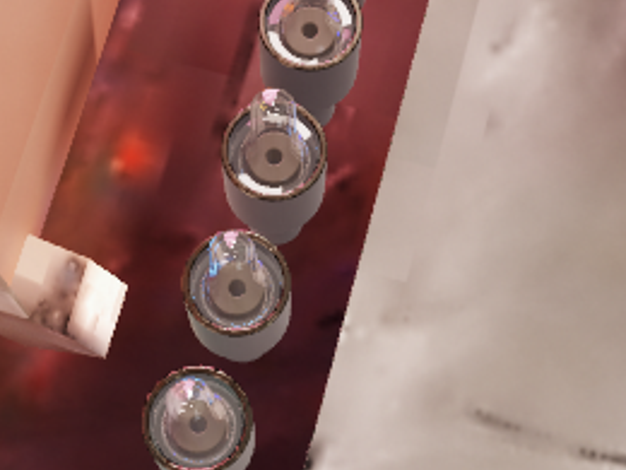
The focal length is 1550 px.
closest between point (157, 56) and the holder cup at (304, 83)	the holder cup at (304, 83)
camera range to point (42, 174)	55.4 cm
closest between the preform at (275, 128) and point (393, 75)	the preform at (275, 128)
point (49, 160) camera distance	56.1 cm
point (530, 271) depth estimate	61.7 cm
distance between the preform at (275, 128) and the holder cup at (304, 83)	6.6 cm
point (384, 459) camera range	60.0 cm
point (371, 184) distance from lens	66.7 cm
